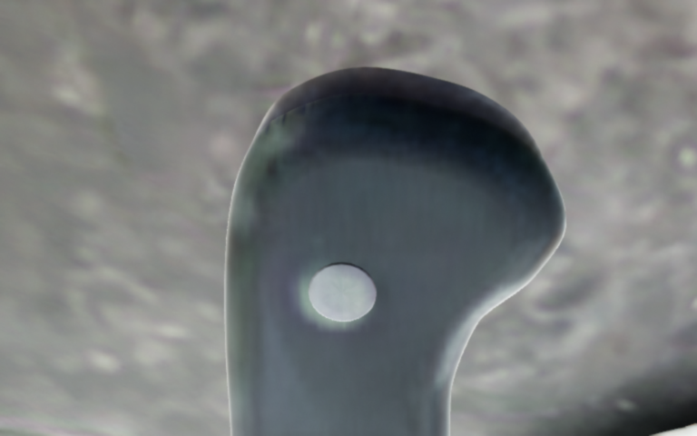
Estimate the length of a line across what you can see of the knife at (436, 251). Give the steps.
Real size ≈ 3.1 cm
Endpoints: (226, 251), (555, 251)
Size in pixels = 555 - 226 = 329 px
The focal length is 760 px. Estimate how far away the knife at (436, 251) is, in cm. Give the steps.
Depth = focal length * real size / size in pixels = 760 * 3.1 / 329 = 7.2 cm
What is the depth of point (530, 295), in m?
0.169
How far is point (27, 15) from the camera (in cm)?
14.8
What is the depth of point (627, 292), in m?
0.167
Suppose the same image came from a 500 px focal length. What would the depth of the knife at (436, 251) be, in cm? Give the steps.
Depth = focal length * real size / size in pixels = 500 * 3.1 / 329 = 4.7 cm
